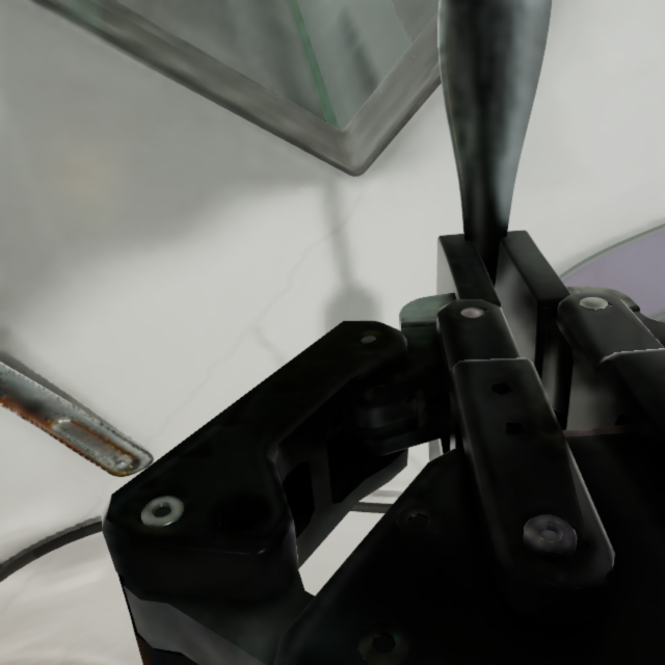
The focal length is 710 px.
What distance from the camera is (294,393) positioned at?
0.344 ft

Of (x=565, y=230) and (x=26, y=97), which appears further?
(x=565, y=230)

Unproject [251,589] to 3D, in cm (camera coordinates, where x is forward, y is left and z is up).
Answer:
(8.1, 0.9, -2.9)

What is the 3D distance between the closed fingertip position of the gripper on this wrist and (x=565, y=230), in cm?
12.9

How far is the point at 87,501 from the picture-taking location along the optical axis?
1.187 ft

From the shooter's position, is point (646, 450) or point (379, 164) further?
point (379, 164)

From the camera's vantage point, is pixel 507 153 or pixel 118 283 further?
pixel 118 283

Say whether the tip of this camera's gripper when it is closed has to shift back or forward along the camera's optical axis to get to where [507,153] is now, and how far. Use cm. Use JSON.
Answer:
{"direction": "back", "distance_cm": 2.4}

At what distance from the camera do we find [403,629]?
0.071 m

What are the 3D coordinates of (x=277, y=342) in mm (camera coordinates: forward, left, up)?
(298, 23, -4)

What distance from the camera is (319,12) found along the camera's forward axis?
15.87 inches

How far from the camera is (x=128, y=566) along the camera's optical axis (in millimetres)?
84

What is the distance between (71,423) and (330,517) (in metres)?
0.218

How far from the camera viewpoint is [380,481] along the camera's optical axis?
4.85 inches

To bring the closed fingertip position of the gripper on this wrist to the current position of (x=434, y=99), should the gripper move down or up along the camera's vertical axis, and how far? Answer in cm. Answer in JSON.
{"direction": "up", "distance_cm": 6.0}

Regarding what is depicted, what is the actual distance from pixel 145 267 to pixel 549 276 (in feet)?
0.531

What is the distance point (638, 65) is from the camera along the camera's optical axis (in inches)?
9.08

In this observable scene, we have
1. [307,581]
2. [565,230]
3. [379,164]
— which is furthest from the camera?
[307,581]

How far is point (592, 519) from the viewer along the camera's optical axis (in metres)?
0.073

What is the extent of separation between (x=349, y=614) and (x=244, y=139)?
180 mm

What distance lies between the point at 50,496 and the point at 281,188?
0.211 m

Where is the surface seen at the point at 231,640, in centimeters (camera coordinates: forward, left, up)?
(7.8, 1.1, -3.4)

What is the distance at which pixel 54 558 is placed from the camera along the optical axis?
1.308 ft

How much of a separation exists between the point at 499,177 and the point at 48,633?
1.496 ft

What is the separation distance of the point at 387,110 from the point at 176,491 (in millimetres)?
186

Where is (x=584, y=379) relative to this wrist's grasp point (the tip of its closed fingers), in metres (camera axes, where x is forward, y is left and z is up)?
(-0.054, -0.005, -0.022)

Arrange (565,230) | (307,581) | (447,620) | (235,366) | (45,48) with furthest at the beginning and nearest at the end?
(307,581), (235,366), (565,230), (45,48), (447,620)
